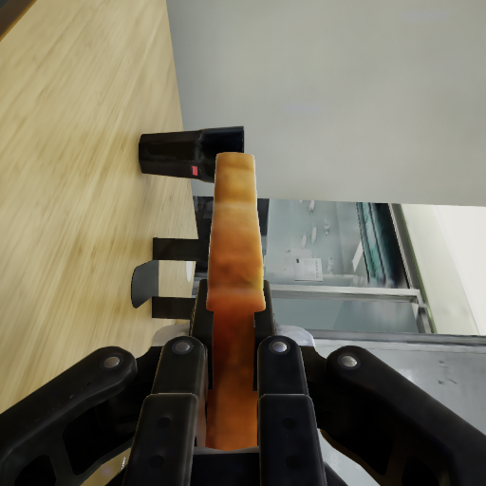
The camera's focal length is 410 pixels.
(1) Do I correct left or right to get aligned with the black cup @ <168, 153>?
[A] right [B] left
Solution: B
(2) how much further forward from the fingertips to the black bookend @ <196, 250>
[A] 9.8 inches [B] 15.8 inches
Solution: B
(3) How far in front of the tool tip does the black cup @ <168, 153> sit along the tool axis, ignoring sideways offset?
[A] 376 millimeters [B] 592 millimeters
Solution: A
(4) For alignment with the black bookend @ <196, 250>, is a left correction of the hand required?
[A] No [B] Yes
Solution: B
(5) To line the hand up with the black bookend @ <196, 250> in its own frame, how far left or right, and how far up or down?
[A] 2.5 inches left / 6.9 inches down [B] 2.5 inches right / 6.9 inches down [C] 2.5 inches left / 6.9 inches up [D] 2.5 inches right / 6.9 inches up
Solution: A
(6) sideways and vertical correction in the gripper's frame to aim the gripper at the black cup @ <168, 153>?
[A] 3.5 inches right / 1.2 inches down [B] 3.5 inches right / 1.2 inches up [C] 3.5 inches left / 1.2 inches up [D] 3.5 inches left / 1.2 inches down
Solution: D
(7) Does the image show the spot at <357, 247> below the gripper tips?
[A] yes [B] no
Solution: B
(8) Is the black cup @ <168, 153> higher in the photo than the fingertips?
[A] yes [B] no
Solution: A
